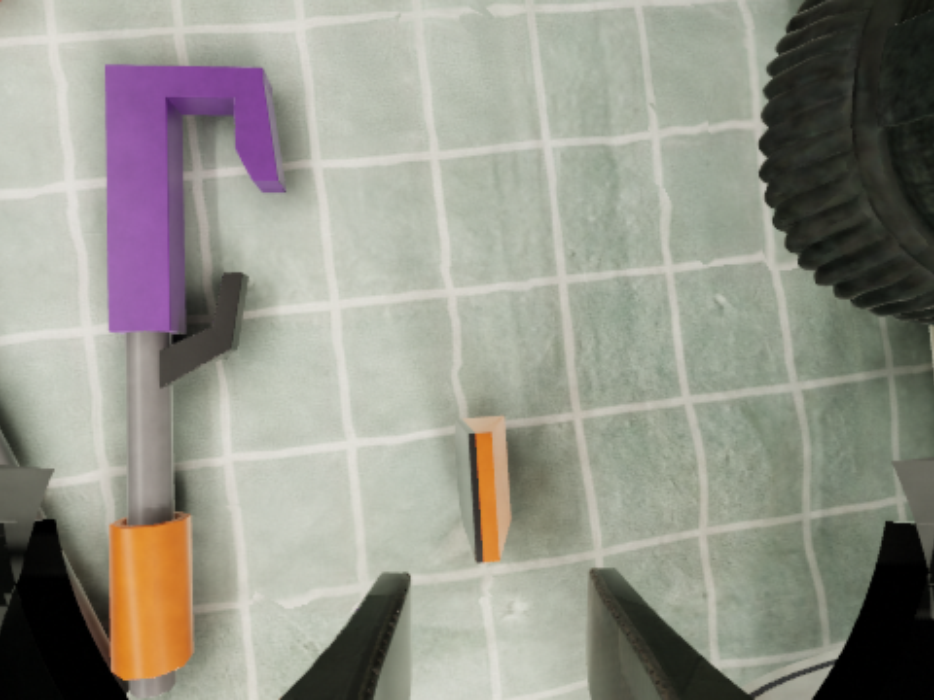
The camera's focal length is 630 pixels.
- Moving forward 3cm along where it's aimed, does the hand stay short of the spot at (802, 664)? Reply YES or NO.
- NO.
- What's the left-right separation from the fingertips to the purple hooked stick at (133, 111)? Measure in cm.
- For the purple hooked stick at (133, 111): 10.9cm left.
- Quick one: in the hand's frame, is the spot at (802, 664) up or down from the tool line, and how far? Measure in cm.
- Shift 2.8cm down.
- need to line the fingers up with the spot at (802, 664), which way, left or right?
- I'd say right.
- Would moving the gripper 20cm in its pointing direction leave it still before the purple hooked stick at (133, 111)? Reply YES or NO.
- NO.
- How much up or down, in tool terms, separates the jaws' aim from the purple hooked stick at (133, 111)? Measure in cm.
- 10.2cm up.
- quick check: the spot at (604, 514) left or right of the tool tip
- Pretty sure it's right.
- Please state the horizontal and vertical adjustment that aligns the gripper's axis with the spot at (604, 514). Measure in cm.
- Move the gripper 3.9cm right and 2.7cm down.
